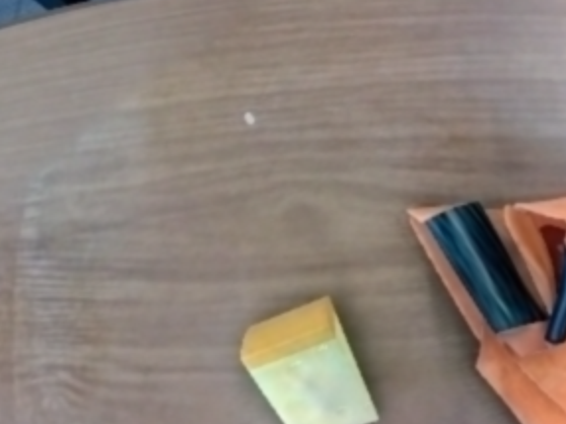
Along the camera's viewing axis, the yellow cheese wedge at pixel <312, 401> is 0.21 m out.
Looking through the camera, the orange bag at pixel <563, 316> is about 0.18 m away.
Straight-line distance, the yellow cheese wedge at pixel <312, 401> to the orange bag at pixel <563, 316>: 0.10 m.
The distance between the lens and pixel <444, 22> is 0.24 m.
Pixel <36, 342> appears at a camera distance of 0.26 m.
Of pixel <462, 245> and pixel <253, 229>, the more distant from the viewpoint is pixel <253, 229>.
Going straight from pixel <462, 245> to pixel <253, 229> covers 0.09 m.
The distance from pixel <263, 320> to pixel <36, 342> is 0.12 m.
